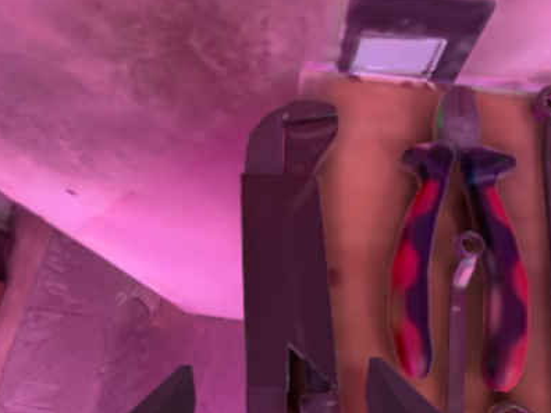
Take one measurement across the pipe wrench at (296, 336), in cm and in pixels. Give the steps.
Real size ≈ 3.7 cm
Edges: (245, 338), (333, 335)
Size in the image = √((333 − 245)² + (338 − 335)²) = 88 px
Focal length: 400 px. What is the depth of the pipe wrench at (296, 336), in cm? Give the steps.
Distance from the camera = focal length × real size ÷ size in the image = 400 × 3.7 ÷ 88 = 16.8 cm
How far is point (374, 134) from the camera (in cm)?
21.4
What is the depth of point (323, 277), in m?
0.17
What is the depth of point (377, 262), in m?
0.19
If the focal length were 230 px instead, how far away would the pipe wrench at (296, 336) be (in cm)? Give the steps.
Distance from the camera = focal length × real size ÷ size in the image = 230 × 3.7 ÷ 88 = 9.7 cm
